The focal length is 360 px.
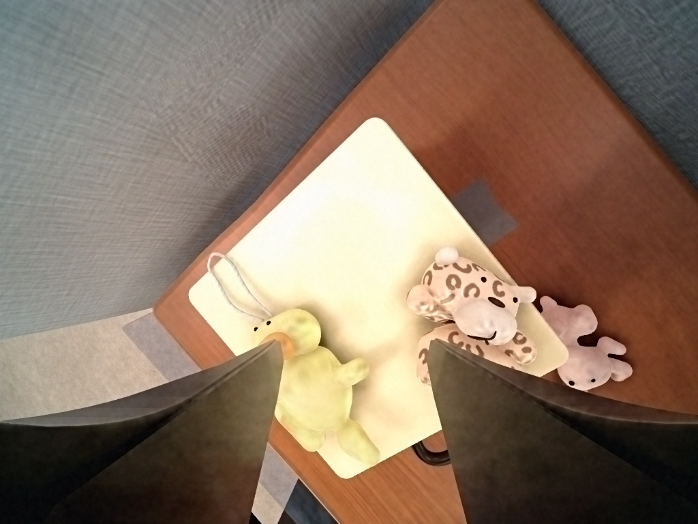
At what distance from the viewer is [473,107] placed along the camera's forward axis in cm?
24.3

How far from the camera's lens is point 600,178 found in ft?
0.770

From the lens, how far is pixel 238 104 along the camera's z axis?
260 mm

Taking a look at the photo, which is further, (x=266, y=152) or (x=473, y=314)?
(x=266, y=152)

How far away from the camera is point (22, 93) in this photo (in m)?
0.168

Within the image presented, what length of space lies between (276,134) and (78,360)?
145.3cm

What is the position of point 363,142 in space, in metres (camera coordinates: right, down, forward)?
(0.007, -0.056, 0.167)

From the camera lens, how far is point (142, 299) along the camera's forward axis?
1.298ft

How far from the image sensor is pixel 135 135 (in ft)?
0.740

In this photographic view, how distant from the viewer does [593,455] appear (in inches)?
1.72

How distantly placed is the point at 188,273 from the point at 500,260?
10.46 inches

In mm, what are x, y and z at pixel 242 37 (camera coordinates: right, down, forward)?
(-65, -137, 219)

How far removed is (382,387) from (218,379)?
0.139m

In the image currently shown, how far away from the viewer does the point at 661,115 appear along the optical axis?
8.58 inches

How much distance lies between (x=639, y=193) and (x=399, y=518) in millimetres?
333

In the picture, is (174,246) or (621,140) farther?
(174,246)

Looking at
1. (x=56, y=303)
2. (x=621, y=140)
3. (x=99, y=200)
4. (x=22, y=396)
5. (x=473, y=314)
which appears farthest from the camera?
(x=22, y=396)

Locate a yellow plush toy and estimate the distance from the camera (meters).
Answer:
(322, 377), 0.174 meters
